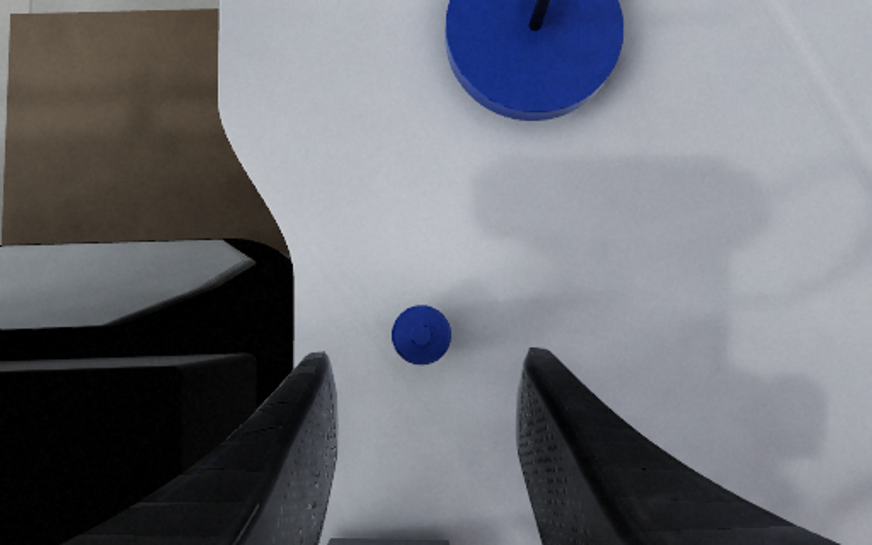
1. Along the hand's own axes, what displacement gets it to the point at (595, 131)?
right: 5.5 centimeters, up: 3.8 centimeters, forward: 8.4 centimeters
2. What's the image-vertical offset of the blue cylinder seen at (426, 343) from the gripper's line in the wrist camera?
up: 0.4 centimeters
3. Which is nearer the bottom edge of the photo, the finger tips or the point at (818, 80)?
the finger tips
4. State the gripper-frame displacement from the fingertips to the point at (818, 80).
right: 12.9 centimeters, up: 5.3 centimeters, forward: 9.2 centimeters
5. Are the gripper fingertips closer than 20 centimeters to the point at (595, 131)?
yes
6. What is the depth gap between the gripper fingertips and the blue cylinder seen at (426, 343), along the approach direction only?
approx. 1.2 centimeters
